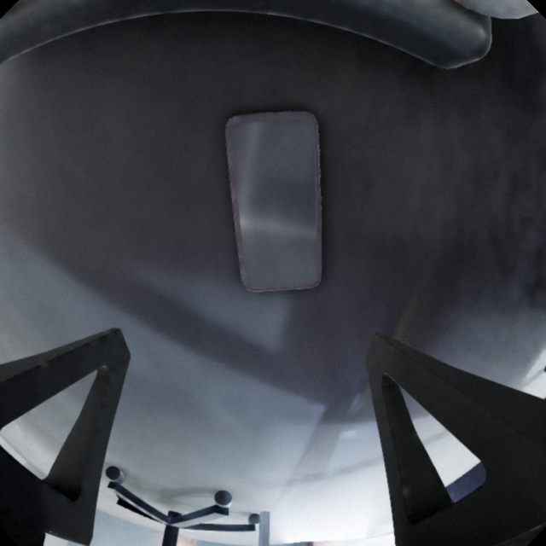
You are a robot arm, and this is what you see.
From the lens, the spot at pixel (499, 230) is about 8.8 in away.
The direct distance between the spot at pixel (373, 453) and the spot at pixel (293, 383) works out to 13.1 in.
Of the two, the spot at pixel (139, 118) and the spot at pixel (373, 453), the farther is the spot at pixel (373, 453).
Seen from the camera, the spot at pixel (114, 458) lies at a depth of 19.2 in.
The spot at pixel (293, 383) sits 12.4 in from the camera.
